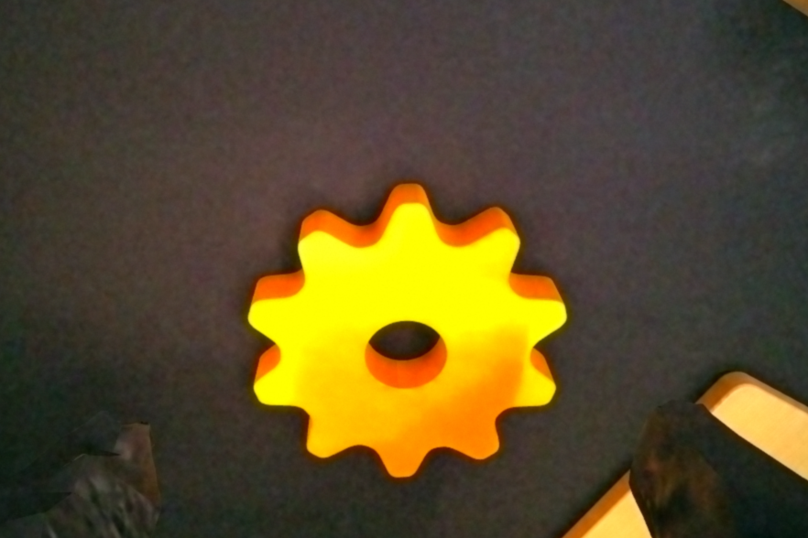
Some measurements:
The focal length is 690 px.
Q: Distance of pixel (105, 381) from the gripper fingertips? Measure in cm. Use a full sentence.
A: The distance separating pixel (105, 381) from the fingertips is 6.4 centimetres.
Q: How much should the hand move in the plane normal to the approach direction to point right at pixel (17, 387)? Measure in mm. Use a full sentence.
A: The sideways and vertical offset from the gripper's axis to pixel (17, 387) is 69 millimetres left and 18 millimetres down.
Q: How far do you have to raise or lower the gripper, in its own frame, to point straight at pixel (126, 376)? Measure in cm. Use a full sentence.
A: In gripper coordinates, the vertical correction needed to align with pixel (126, 376) is 1.5 centimetres down.
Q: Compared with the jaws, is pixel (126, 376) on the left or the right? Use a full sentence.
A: Relative to my fingers, pixel (126, 376) is on my left.
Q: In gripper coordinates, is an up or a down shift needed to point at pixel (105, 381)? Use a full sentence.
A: In the tool frame, the vertical direction toward pixel (105, 381) is down.
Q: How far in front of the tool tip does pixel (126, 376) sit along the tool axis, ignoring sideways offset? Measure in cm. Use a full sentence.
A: The forward distance from the fingertips along the gripper's axis to pixel (126, 376) is 3.3 centimetres.
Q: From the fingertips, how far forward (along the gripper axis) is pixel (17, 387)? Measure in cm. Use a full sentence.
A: Depth-wise, along the approach, pixel (17, 387) lies in front of the fingers by 3.3 centimetres.
